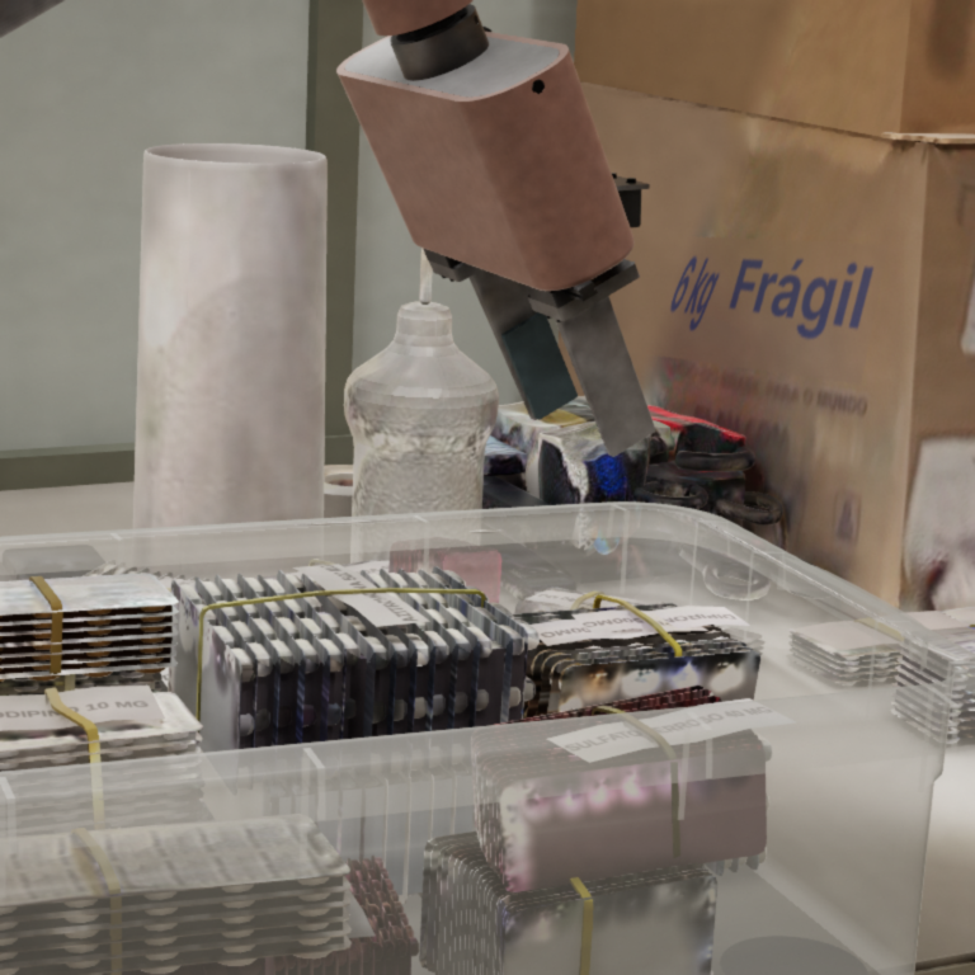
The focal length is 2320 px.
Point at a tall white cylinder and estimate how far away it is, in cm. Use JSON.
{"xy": [229, 290], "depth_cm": 110.9}
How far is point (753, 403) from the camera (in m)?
1.283
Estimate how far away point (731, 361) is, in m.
1.299
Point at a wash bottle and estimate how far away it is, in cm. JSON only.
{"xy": [408, 429], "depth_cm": 115.6}
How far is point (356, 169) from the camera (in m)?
1.453
